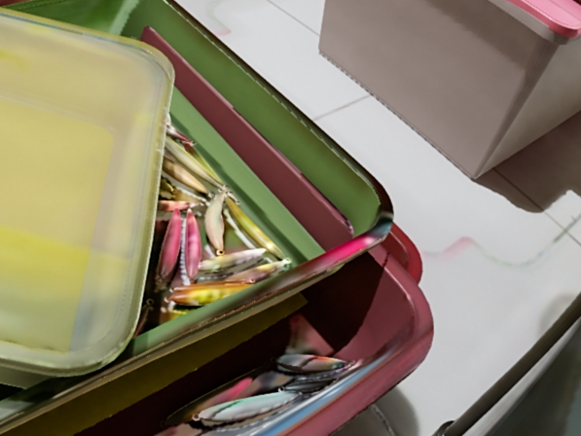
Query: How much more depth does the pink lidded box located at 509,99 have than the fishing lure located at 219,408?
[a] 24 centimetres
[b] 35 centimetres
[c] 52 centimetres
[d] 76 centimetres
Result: a
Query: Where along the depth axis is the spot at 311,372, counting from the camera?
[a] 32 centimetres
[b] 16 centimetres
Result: a
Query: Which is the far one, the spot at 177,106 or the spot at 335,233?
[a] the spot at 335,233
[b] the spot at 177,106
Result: b
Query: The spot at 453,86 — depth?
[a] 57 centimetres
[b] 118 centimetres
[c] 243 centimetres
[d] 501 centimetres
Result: a
